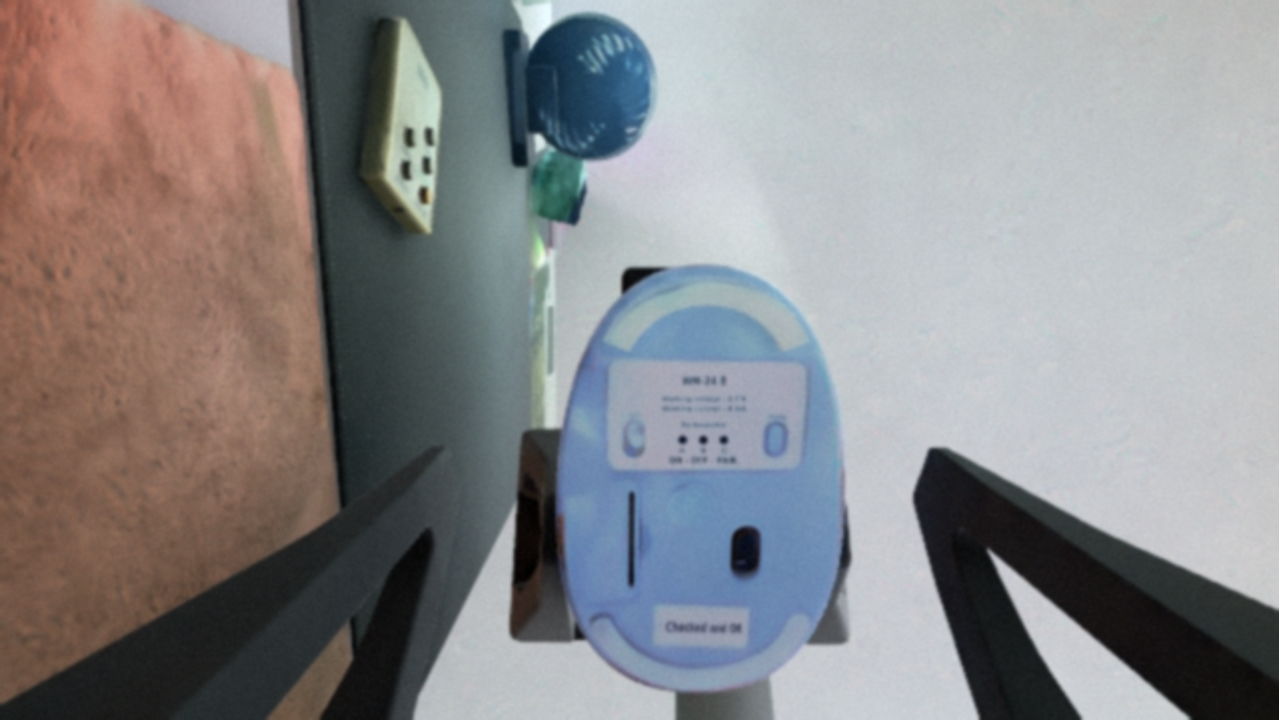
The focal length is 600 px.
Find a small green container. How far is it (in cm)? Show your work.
Position in the image: (566, 177)
Endpoints: (531, 179), (587, 193)
Size in pixels = sqrt((587 - 531)**2 + (193 - 179)**2) = 58 px
Real size ~ 6.1 cm
Distance from the camera = focal length * real size / size in pixels = 600 * 6.1 / 58 = 63.1 cm
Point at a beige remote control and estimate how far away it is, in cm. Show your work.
Position in the image: (398, 163)
Endpoints: (395, 217), (409, 28)
Size in pixels = sqrt((409 - 395)**2 + (217 - 28)**2) = 190 px
Real size ~ 8.1 cm
Distance from the camera = focal length * real size / size in pixels = 600 * 8.1 / 190 = 25.6 cm
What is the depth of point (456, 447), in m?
0.375
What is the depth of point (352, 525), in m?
0.081
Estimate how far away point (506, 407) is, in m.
0.514
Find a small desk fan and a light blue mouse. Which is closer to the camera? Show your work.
Small desk fan: pixel (554, 99), depth ~ 50.6 cm
Light blue mouse: pixel (728, 511), depth ~ 12.5 cm
Compare the depths: 12.5 < 50.6
Closer to the camera: light blue mouse
